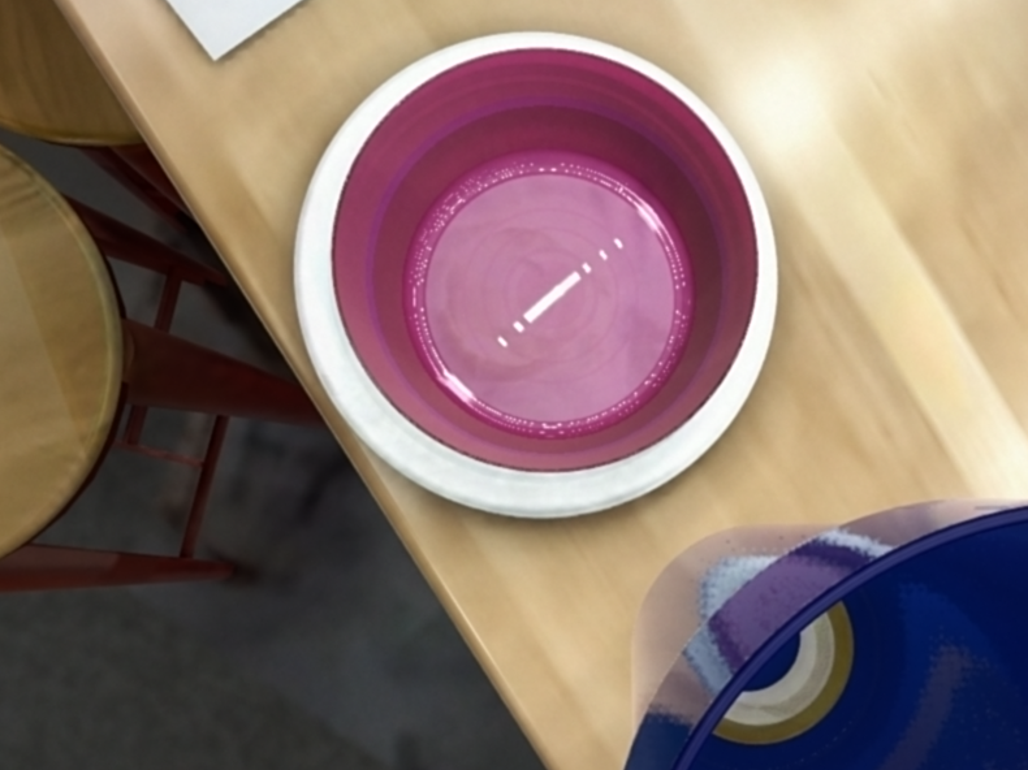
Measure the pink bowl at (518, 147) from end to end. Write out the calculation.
Actual span ≈ 12.2 cm
Edges: (392, 107), (697, 412)
Span in the image = √((697 - 392)² + (412 - 107)²) = 431 px
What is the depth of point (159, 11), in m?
0.30
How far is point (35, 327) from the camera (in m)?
0.60
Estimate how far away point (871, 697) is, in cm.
22.8
